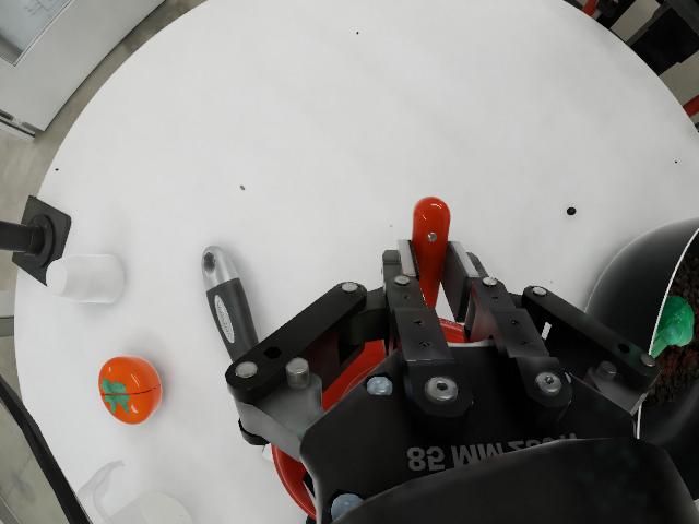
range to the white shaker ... 9 inches
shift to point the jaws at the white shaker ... left 10 inches, down 2 inches
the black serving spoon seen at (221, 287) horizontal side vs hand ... left
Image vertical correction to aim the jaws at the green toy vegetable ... down
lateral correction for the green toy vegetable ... right 9 inches
